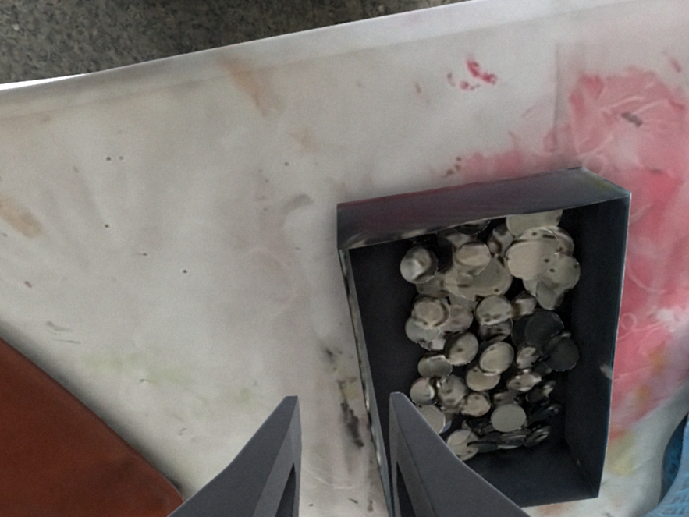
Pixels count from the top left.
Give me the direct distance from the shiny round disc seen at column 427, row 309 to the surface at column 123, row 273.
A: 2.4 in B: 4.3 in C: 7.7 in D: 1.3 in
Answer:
B: 4.3 in
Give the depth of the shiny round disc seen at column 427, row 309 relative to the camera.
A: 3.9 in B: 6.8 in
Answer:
B: 6.8 in
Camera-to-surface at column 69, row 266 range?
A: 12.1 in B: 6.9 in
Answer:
B: 6.9 in
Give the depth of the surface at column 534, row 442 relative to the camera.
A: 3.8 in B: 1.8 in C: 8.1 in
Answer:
C: 8.1 in
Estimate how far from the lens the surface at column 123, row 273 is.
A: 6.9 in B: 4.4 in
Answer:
A: 6.9 in
